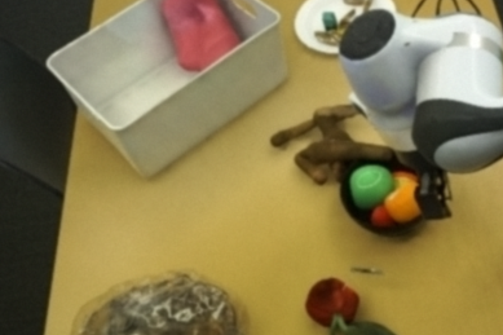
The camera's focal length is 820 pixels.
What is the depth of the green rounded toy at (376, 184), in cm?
143.0
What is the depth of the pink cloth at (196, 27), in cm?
174.4
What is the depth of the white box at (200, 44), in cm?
160.8
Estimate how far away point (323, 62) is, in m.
1.72
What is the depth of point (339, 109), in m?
1.52
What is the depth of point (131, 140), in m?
1.47
